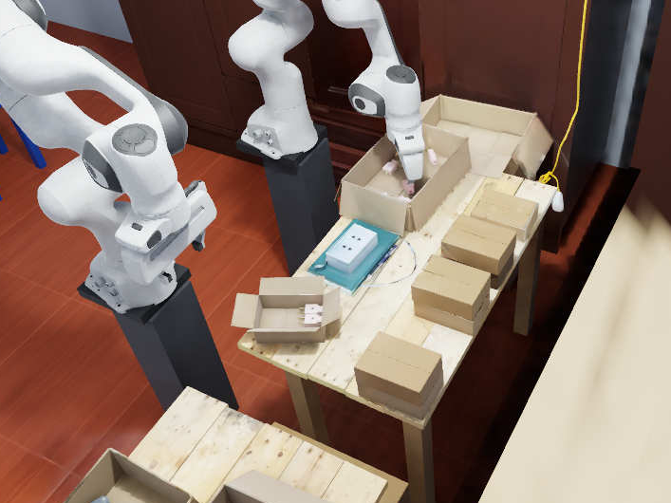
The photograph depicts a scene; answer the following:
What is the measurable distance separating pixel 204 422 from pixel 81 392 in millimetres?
962

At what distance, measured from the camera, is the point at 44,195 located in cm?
148.4

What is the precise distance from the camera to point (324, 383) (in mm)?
1579

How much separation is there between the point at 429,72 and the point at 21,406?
1600 millimetres

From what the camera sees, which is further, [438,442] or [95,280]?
[438,442]

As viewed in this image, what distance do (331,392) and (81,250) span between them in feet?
3.858

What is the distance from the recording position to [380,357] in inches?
57.61

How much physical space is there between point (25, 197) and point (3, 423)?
43.02 inches

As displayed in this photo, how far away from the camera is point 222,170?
9.973ft

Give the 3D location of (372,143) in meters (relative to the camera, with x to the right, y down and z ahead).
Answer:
(0.129, -0.372, 2.567)

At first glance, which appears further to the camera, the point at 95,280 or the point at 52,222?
the point at 52,222

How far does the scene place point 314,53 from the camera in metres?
2.407

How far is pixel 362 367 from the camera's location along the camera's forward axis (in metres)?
1.452

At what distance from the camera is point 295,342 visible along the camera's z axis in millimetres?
1646

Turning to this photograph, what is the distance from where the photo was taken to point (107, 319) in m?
2.544

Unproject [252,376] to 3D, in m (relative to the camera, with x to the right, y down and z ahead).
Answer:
(-0.250, 0.381, 2.292)

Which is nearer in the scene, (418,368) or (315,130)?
(418,368)
